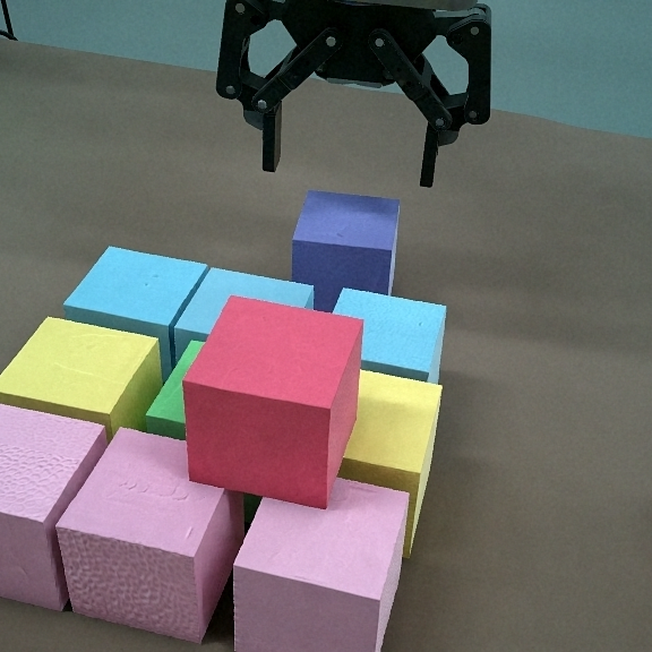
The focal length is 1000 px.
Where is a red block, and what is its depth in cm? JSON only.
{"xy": [275, 387], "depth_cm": 40.0}
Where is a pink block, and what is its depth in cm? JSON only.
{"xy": [139, 556], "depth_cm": 41.2}
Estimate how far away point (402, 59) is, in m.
0.533
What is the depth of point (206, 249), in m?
0.691
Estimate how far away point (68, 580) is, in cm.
43.4
